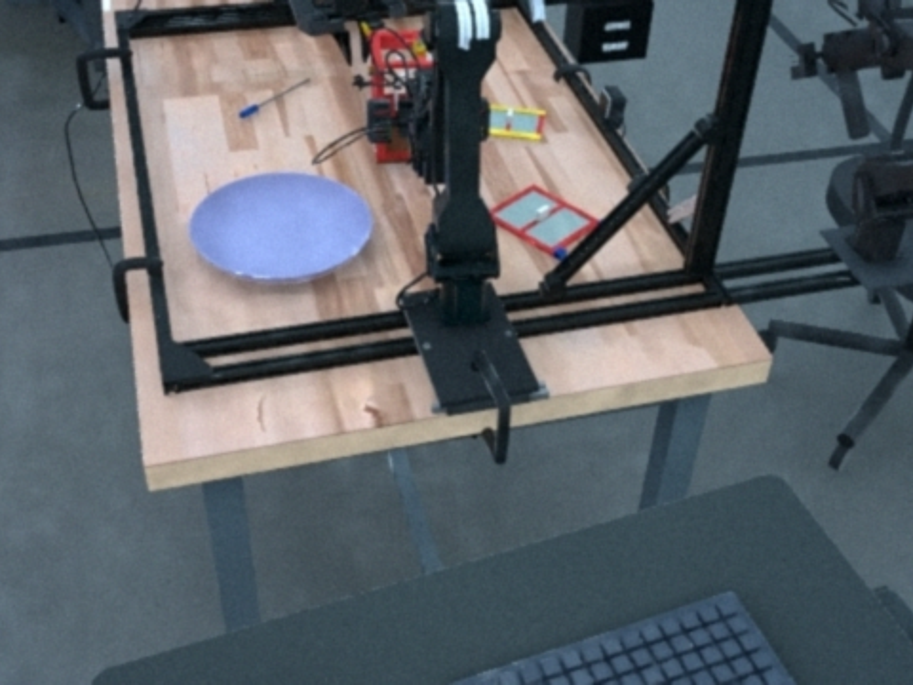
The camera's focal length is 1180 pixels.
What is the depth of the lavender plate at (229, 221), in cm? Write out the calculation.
Actual size ~ 25.5 cm
Edges: (188, 227), (372, 227)
Size in pixels = 372 - 188 = 184 px
Distance = focal length * actual size / size in pixels = 1180 * 25.5 / 184 = 163.5 cm
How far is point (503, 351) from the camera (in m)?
1.492
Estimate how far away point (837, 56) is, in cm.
165.7
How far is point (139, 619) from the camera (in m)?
2.075
